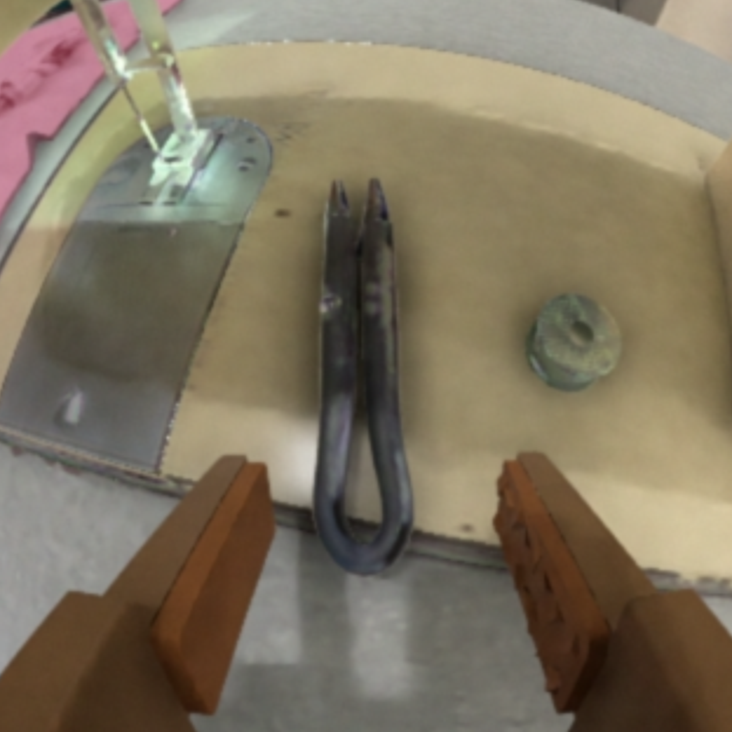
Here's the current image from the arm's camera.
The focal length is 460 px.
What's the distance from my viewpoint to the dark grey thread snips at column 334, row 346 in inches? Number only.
3.8
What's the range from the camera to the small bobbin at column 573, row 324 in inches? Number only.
3.8
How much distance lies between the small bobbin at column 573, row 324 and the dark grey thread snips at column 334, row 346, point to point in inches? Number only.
2.1
